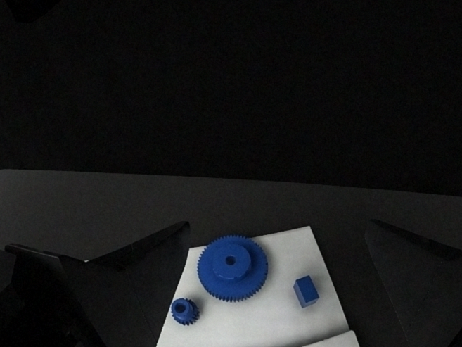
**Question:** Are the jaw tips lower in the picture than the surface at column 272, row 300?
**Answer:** no

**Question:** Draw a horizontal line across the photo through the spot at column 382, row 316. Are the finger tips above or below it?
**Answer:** above

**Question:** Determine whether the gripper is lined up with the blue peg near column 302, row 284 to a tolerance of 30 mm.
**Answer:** no

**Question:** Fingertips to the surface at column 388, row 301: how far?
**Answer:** approx. 159 mm

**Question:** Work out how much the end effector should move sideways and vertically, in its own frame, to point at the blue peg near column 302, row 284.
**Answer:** 24 mm right, 70 mm down

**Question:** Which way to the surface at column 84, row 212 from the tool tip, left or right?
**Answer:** left

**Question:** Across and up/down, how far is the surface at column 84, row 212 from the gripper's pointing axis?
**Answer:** 242 mm left, 59 mm down

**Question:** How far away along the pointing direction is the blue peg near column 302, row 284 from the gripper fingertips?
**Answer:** approx. 40 mm

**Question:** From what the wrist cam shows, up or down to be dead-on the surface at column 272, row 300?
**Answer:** down

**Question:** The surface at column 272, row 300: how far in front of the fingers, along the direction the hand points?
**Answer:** approx. 48 mm

